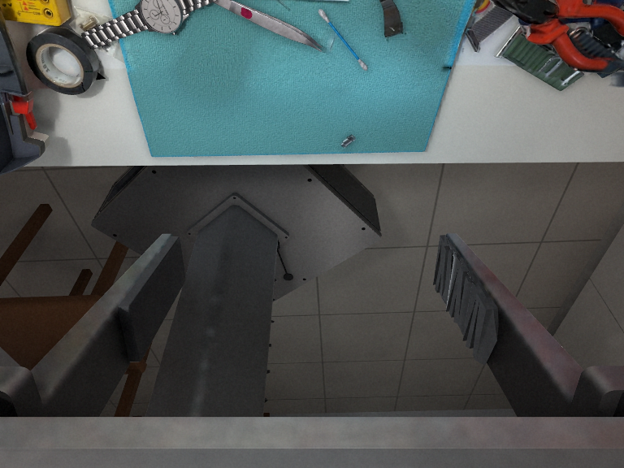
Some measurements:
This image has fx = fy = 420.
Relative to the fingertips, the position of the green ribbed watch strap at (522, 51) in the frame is higher.
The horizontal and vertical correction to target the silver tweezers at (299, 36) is 11mm to the left and 86mm up.
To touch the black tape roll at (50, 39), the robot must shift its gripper 248mm to the left, 84mm up and 296mm forward.
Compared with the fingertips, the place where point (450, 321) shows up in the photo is lower.
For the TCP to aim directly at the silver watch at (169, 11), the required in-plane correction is 132mm to the left and 107mm up.
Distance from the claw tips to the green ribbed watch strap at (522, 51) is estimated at 391mm.
